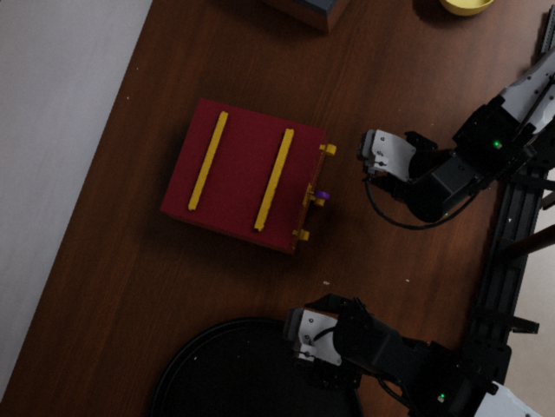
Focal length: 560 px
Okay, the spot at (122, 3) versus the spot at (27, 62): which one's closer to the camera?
The nearer one is the spot at (27, 62).
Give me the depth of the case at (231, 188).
94.2 centimeters from the camera.
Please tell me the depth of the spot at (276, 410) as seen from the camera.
Close to 93.7 centimeters.
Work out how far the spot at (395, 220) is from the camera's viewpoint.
Close to 97.7 centimeters.
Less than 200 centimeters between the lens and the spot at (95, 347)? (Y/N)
Y.
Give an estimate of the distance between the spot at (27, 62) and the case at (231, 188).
About 36.5 centimeters apart.
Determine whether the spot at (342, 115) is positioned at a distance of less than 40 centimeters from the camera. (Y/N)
N.
